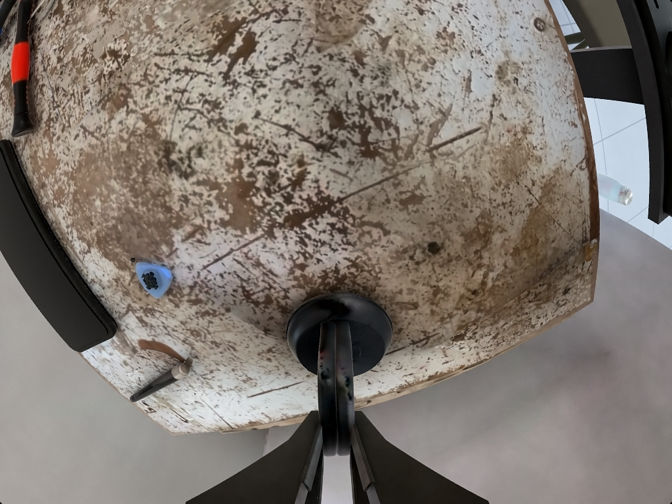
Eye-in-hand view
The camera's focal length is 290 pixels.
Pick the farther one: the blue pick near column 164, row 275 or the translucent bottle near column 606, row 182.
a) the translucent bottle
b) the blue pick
a)

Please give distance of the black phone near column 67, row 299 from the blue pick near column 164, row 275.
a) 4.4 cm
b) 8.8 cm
b)

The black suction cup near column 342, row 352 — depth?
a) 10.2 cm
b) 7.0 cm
a)

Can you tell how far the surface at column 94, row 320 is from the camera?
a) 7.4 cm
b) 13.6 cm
b)

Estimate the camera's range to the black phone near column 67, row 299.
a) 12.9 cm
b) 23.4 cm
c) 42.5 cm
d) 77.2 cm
a)

